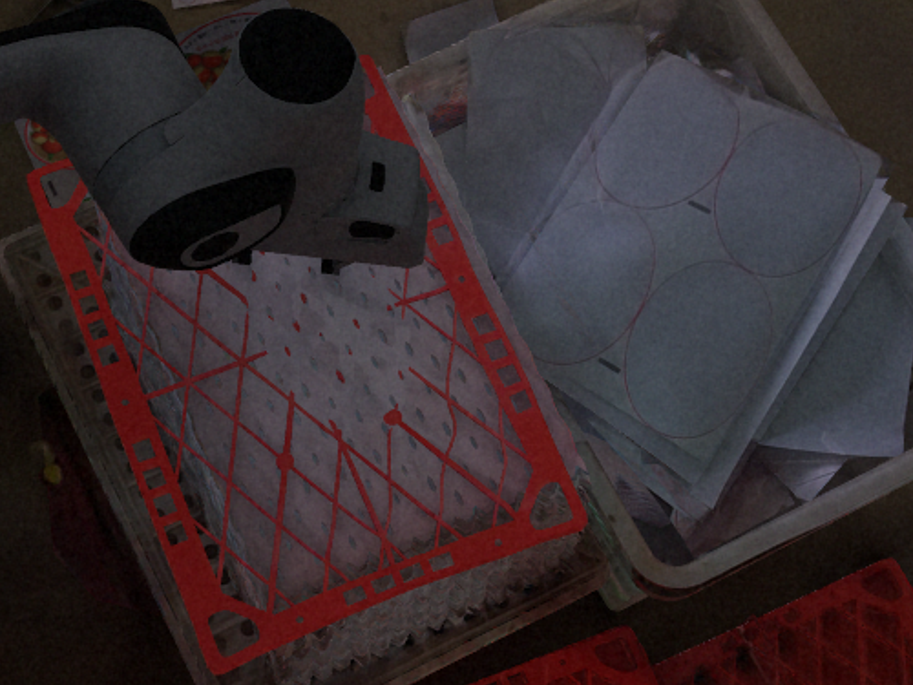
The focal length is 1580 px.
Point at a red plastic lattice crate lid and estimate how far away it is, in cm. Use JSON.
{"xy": [466, 554], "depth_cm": 112.9}
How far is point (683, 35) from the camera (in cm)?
156.2
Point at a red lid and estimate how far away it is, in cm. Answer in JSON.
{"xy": [588, 660], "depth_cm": 132.6}
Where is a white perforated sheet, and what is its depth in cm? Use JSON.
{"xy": [353, 338], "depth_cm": 118.2}
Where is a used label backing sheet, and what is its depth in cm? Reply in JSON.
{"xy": [680, 313], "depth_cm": 134.9}
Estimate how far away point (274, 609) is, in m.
1.137
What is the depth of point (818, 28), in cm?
178.4
